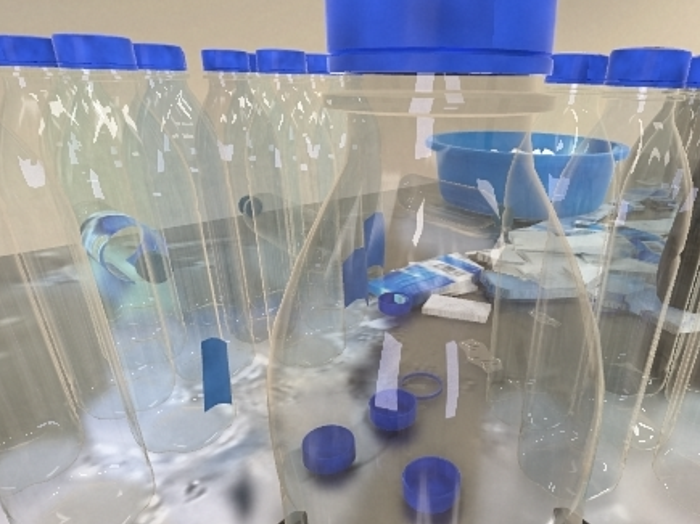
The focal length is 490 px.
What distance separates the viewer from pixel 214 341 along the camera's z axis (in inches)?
10.68

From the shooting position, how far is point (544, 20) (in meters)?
0.055

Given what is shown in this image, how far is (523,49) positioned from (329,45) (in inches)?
0.90

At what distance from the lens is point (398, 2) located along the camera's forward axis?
0.053 metres

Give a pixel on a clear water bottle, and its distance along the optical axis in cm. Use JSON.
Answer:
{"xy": [467, 362], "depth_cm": 5.4}

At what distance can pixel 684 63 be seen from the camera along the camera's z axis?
164 mm

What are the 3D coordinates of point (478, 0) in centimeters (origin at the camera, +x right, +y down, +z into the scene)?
(1.4, -2.6, 5.1)

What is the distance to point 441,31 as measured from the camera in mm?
52

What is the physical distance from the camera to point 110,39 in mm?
228

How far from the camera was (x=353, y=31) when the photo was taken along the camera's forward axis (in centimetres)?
5.8

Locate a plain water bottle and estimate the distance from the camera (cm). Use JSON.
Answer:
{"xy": [20, 286], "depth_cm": 18.6}

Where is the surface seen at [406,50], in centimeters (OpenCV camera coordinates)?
(0.7, -2.2, 5.5)

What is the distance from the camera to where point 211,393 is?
27.3 cm

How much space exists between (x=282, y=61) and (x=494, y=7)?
0.269m
